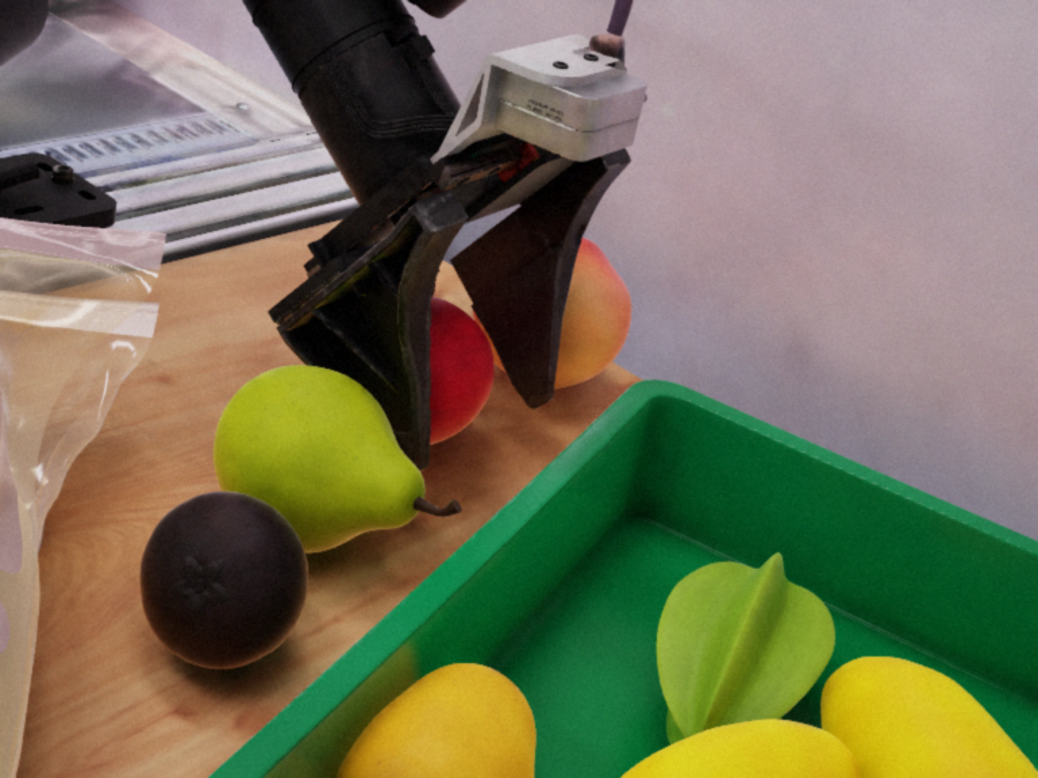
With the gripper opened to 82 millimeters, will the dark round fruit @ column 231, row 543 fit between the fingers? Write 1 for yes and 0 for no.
1
